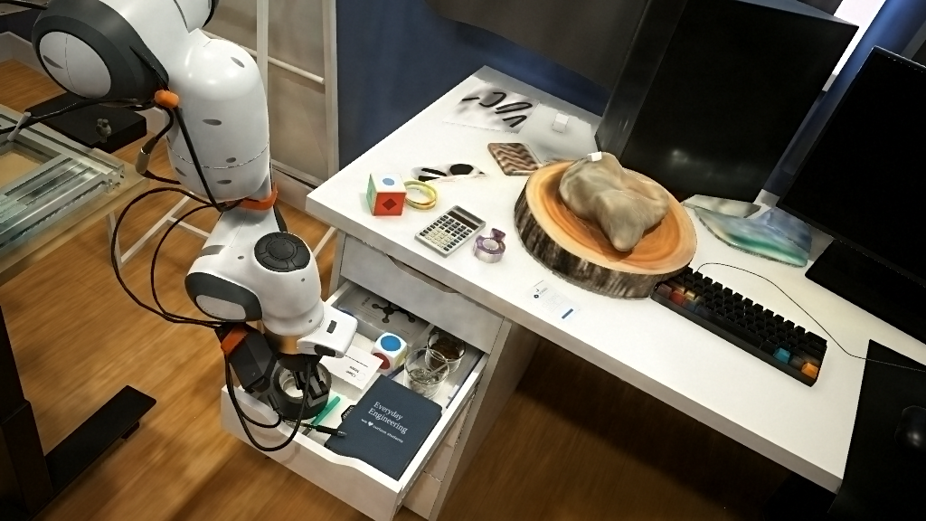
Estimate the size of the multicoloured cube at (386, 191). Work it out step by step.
Actual size ≈ 7.7 cm
Opposite edges: (386, 172), (386, 216)
Size in the image = 216 - 172 = 44 px
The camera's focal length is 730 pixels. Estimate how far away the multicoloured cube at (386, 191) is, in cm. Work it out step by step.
Depth = focal length × actual size / size in the image = 730 × 7.7 / 44 = 127.8 cm
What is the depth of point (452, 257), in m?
1.270
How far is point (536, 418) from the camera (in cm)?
201.5
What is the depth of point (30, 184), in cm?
111.7
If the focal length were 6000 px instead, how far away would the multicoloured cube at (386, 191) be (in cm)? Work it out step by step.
Depth = focal length × actual size / size in the image = 6000 × 7.7 / 44 = 1050.0 cm
